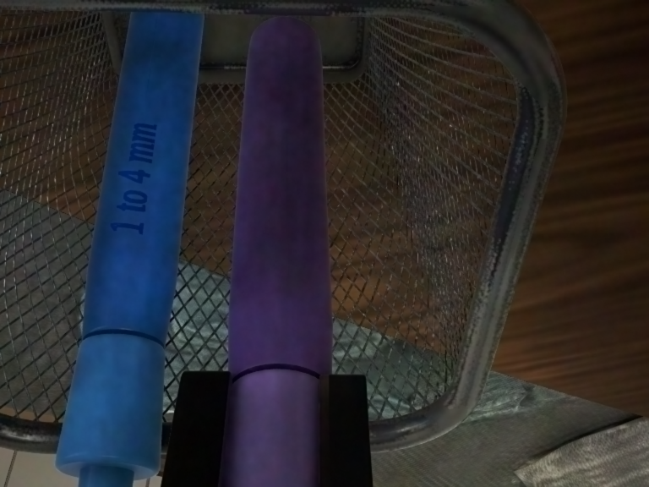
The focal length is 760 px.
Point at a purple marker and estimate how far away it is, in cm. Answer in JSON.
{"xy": [288, 237], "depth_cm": 12.4}
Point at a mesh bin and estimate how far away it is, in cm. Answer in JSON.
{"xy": [534, 111], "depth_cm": 8.7}
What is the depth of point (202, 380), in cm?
10.7
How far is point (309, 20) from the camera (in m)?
0.195
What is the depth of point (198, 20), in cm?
18.1
